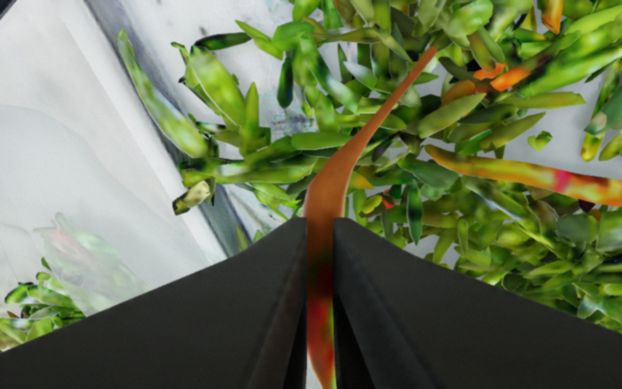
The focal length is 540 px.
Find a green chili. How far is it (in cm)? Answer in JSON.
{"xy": [193, 139], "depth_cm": 23.3}
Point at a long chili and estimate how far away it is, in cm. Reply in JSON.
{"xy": [600, 194], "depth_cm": 20.6}
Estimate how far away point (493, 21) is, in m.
0.19
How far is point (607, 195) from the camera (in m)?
0.21
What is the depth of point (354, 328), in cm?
6.3
